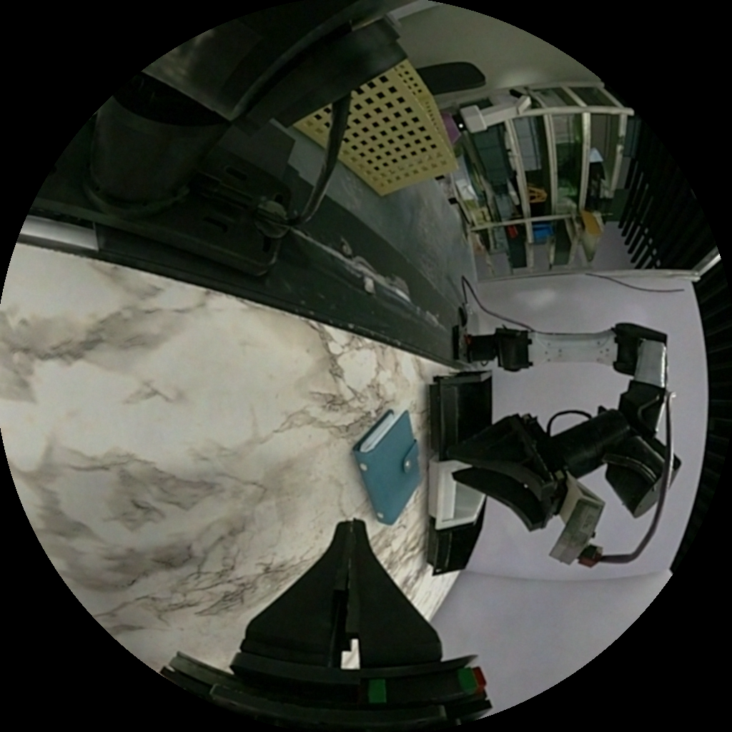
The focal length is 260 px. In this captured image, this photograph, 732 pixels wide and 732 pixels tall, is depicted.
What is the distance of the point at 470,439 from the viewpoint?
25.2cm

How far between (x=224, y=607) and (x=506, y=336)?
1.907 ft

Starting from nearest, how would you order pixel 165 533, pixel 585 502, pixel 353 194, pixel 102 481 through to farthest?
pixel 102 481
pixel 165 533
pixel 585 502
pixel 353 194

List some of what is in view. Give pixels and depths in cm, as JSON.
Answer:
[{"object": "black bin", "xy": [453, 547], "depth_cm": 40.4}, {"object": "pale yellow basket", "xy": [350, 156], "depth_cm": 21.3}, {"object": "blue card holder", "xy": [393, 439], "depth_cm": 23.8}]

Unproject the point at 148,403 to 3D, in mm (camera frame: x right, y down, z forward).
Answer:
(-107, 18, 93)

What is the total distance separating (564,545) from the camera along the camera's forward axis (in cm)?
11.1

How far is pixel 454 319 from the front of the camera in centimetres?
51.8

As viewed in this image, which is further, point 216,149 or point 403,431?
point 403,431

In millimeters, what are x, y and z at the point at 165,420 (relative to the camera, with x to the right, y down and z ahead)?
(-102, 28, 100)

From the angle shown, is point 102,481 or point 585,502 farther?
point 585,502

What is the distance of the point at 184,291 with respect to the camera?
0.110 m

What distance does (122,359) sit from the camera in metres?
0.082

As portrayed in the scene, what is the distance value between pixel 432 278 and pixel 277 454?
0.376m

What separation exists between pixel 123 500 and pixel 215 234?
146 mm

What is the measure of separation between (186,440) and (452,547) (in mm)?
514

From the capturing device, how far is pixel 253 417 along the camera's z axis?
145mm

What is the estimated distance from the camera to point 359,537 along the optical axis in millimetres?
91

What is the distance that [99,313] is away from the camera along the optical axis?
71mm
